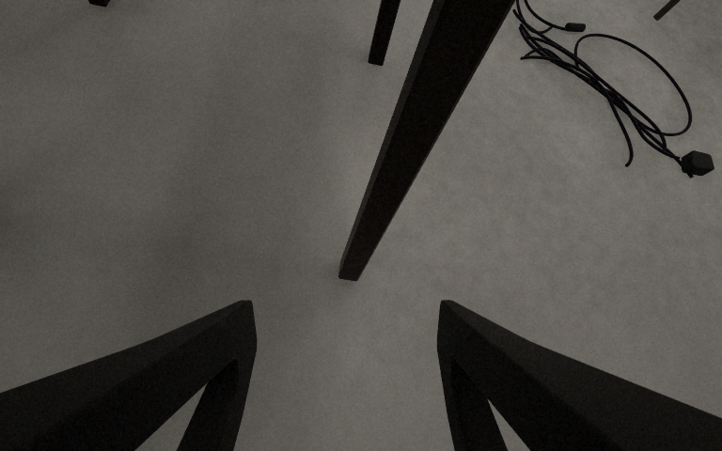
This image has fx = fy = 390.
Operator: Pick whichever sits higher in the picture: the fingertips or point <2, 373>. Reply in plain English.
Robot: In the picture, the fingertips appear higher than point <2, 373>.
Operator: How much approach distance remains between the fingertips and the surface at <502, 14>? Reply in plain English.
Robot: Measured along the approach axis, the fingertips are short of the surface at <502, 14> by 158 mm.
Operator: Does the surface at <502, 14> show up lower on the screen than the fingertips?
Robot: No.
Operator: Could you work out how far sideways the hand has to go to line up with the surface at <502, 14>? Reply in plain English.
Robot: The side-to-side move that centers the gripper on the surface at <502, 14> is 81 mm right.
